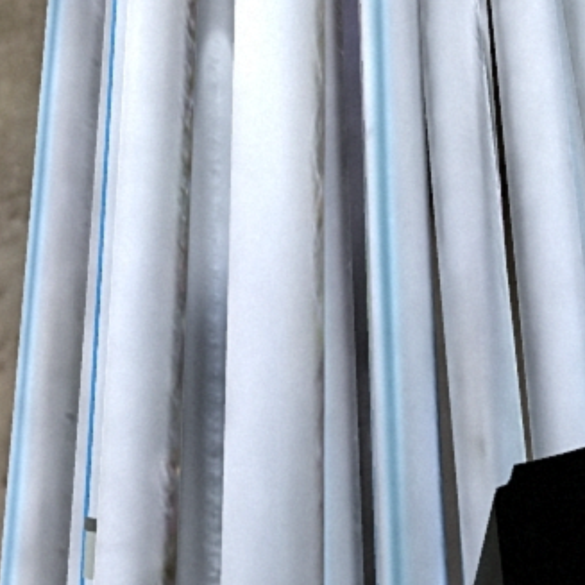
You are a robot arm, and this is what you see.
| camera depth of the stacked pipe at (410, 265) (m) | 0.152 |
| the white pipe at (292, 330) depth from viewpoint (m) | 0.104 |
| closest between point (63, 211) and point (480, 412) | point (480, 412) |
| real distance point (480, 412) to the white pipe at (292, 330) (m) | 0.063 |
